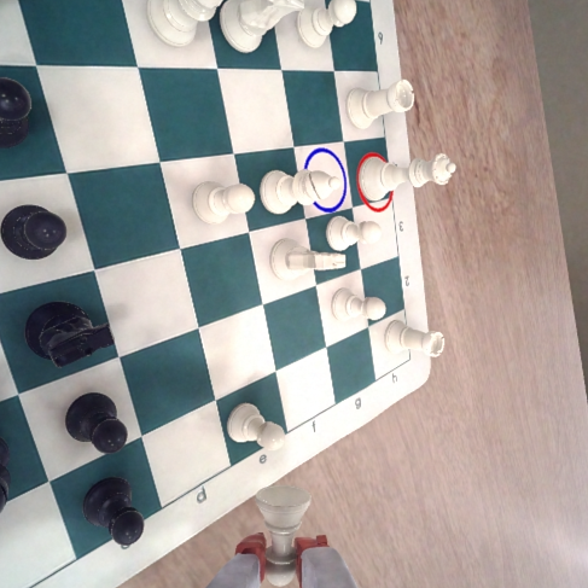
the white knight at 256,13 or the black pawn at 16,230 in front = black pawn
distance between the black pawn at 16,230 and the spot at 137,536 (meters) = 0.120
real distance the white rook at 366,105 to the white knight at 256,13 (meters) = 0.085
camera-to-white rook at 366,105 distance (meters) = 0.260
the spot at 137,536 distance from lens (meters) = 0.172
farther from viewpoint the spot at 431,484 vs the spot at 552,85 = spot at 552,85
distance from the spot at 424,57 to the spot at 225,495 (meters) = 0.304
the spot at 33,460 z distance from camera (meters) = 0.176
